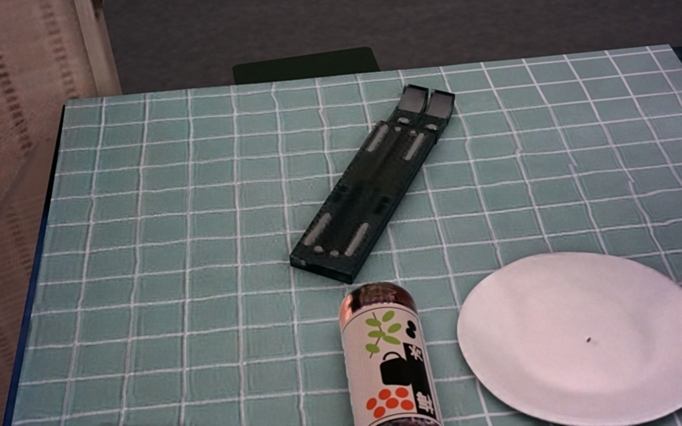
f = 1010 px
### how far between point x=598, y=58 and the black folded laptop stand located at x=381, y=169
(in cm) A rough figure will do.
32 cm

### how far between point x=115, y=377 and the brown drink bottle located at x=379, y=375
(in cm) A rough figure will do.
23 cm

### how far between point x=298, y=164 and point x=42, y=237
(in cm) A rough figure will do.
25 cm

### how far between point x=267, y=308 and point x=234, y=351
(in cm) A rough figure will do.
5 cm

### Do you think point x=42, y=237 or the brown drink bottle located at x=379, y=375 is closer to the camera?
the brown drink bottle located at x=379, y=375

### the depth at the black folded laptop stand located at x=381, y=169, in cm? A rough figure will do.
97 cm

